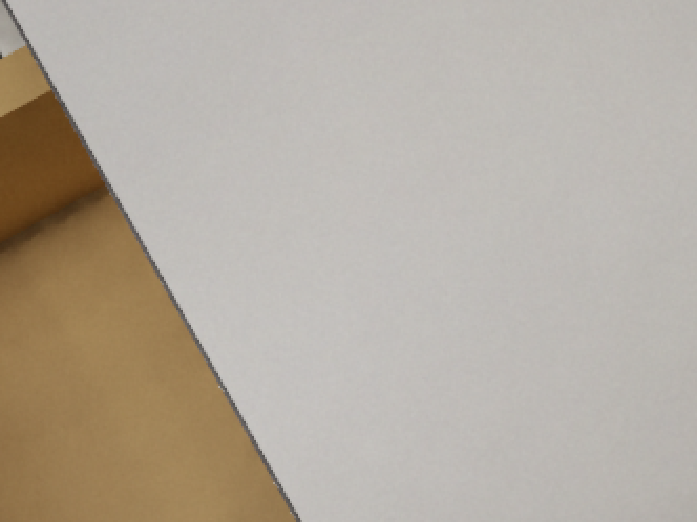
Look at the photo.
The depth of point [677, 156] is 29.7 cm.
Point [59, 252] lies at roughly 45.8 cm from the camera.
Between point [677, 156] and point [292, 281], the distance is 7.4 cm.
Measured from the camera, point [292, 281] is 29.4 cm away.
